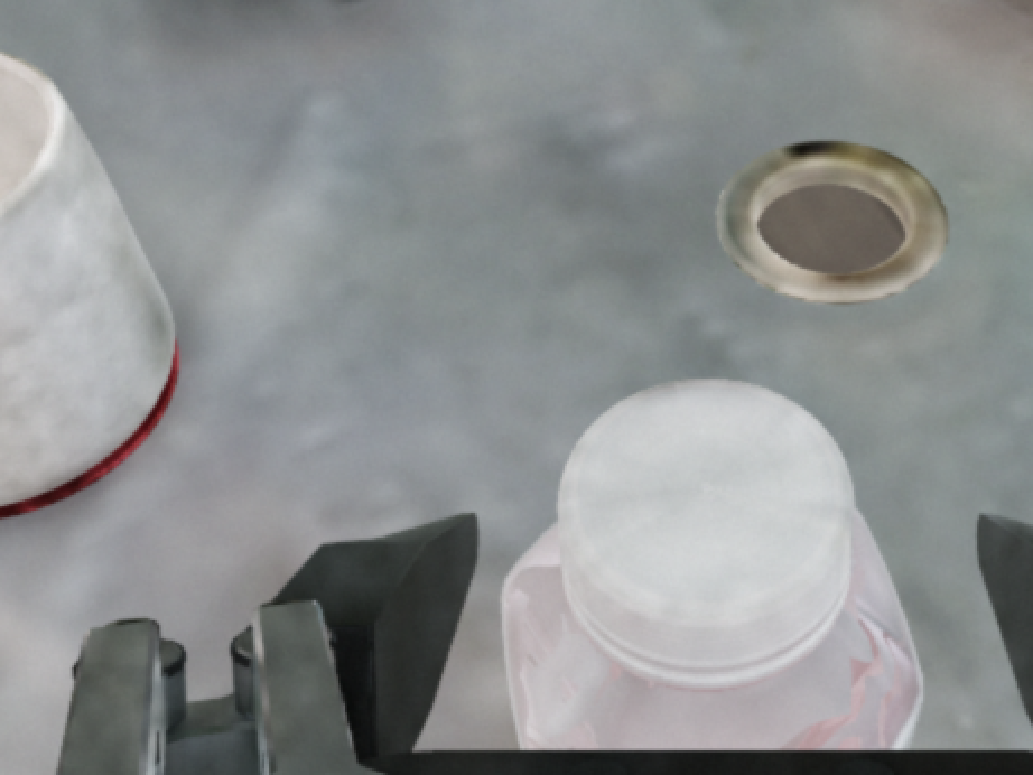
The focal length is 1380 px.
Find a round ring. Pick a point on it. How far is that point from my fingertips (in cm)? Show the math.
Where the fingertips would meet: at (726, 516), depth ≈ 19.9 cm
Round ring: at (740, 195), depth ≈ 46.3 cm
Forward = object depth − fingertip depth = 46.3 − 19.9 = 26.4 cm
Right of the fingertips ≈ 0.6 cm
Down from the fingertips ≈ -5.6 cm
Distance = √(forward² + right² + down²) = √(26.4² + 0.6² + (-5.6)²) = 27.0 cm
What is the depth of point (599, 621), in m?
0.188
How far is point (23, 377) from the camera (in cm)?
34.7
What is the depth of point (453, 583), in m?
0.177
